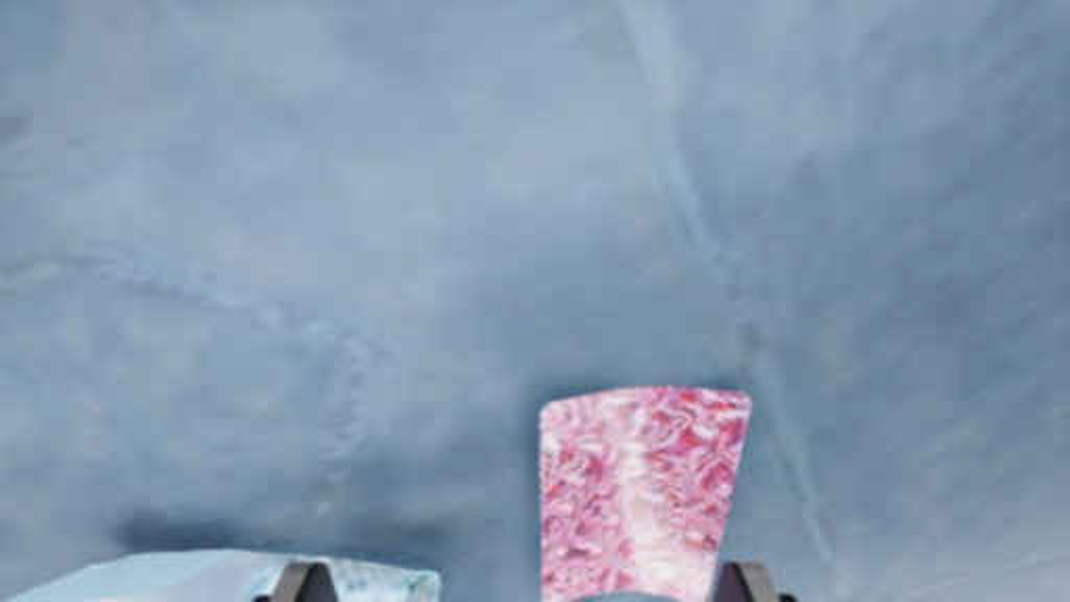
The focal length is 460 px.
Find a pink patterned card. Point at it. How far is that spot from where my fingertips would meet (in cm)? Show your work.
Where the fingertips would meet: at (526, 560), depth ≈ 10.8 cm
Pink patterned card: at (623, 450), depth ≈ 13.3 cm
Ahead = object depth - fingertip depth = 13.3 - 10.8 = 2.5 cm
Right of the fingertips ≈ 2.8 cm
Down from the fingertips ≈ -1.7 cm
Total distance = √(ahead² + right² + down²) = √(2.5² + 2.8² + (-1.7)²) = 4.1 cm
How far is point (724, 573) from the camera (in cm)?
9.9
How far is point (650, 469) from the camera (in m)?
0.137
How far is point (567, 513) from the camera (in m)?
0.139
